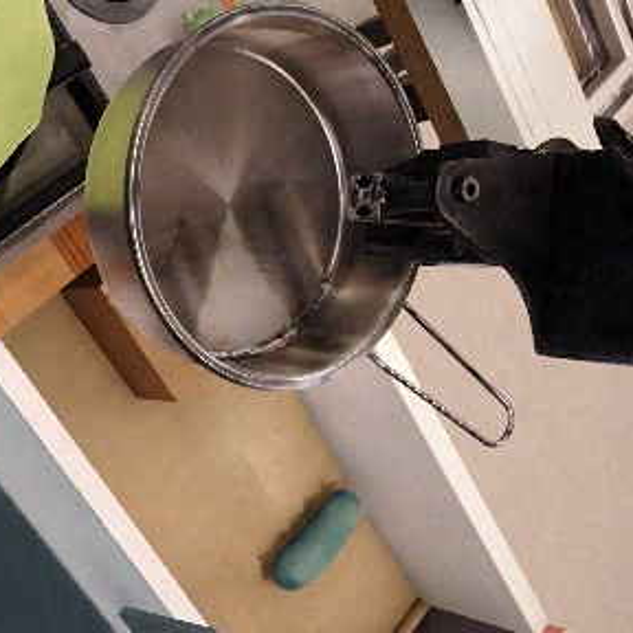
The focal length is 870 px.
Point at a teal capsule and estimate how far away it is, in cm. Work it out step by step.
Location: (337, 508)
Opposite edges: (278, 586), (358, 496)
Apparent size = √((358 − 278)² + (586 − 496)²) = 120 px
True size ≈ 6.7 cm
Depth = focal length × true size ÷ apparent size = 870 × 6.7 ÷ 120 = 48.6 cm
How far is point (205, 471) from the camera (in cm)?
45.0
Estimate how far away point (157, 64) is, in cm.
21.1
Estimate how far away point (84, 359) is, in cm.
40.8
